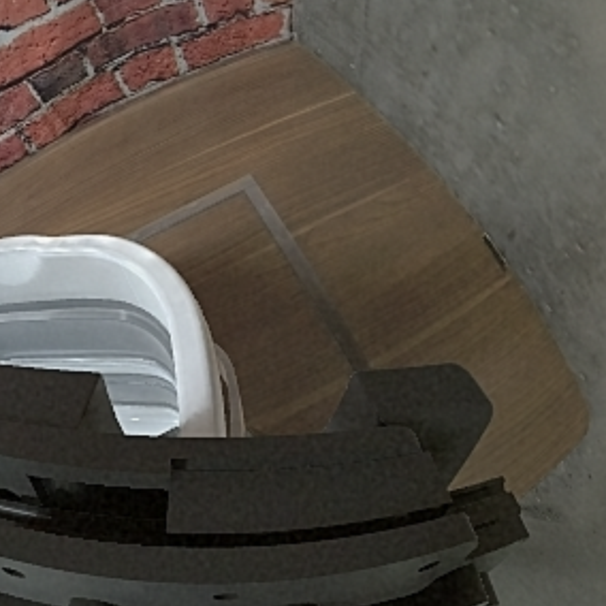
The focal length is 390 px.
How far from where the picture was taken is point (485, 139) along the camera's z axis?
1.237 ft

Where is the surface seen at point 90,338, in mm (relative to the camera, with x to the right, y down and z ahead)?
(-127, 24, 213)

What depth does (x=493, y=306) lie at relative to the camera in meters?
0.43

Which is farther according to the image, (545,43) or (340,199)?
(340,199)

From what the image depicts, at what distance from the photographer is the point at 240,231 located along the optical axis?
45.1 cm

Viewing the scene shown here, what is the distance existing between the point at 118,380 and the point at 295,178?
331mm

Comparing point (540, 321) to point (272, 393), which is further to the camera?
point (540, 321)

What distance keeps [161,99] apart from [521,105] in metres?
0.51

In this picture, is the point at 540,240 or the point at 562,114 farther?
the point at 540,240

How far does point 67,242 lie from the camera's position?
6.31 inches

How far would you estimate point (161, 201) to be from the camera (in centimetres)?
46.4

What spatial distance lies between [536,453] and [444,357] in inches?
6.37

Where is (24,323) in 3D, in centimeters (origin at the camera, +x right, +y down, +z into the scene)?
(-16.7, 1.6, 19.6)

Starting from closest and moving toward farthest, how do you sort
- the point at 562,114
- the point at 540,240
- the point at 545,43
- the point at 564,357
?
1. the point at 545,43
2. the point at 562,114
3. the point at 540,240
4. the point at 564,357

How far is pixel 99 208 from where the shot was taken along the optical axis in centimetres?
46.0

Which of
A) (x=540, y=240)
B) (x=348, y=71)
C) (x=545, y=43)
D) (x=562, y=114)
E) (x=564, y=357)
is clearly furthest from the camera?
(x=348, y=71)

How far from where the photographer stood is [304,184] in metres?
0.47

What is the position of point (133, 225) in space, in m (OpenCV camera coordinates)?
(-0.211, -0.097, 0.451)

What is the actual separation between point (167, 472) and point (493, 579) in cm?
120.4

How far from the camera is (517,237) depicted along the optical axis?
1.342 feet

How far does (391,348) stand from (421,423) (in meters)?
0.37

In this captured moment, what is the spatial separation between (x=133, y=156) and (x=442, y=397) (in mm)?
553

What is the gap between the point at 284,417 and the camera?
38.2cm
